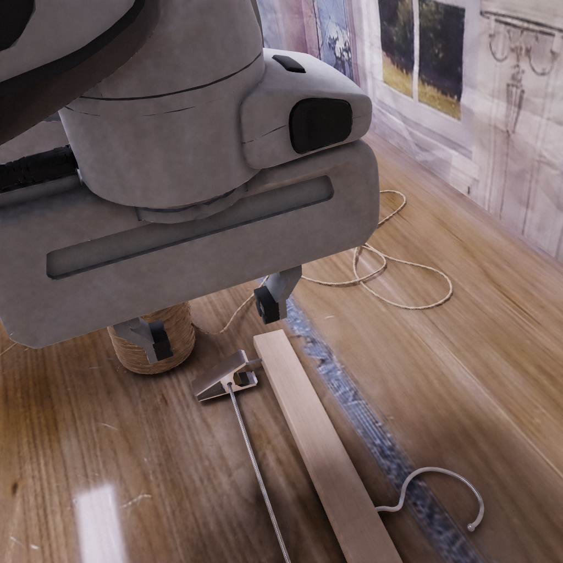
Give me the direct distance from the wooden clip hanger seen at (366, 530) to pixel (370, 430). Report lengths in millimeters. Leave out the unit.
84
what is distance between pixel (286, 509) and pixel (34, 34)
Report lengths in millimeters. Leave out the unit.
324
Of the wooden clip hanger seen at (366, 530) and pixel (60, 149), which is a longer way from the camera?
wooden clip hanger seen at (366, 530)
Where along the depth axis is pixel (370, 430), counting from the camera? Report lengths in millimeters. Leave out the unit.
407
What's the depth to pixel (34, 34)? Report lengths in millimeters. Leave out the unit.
128
